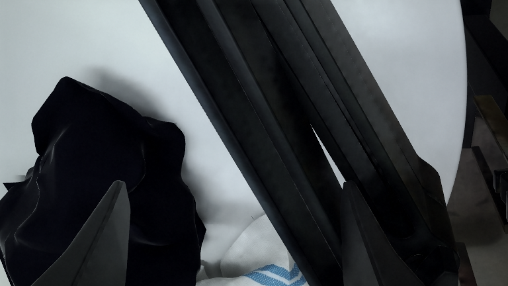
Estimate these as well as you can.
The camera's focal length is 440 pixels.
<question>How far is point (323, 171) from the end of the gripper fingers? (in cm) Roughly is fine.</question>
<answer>about 3 cm</answer>
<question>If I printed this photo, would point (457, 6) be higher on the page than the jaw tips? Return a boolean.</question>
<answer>true</answer>
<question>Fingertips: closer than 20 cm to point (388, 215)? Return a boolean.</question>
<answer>true</answer>
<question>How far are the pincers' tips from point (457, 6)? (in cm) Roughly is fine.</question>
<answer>about 26 cm</answer>
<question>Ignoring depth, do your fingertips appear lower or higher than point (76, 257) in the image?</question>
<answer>higher</answer>
